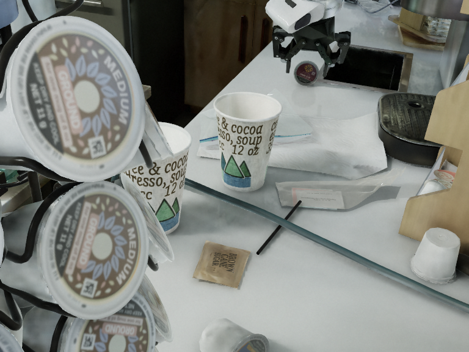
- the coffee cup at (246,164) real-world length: 0.131 metres
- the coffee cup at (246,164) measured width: 0.072 metres
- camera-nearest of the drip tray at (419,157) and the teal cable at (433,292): the teal cable
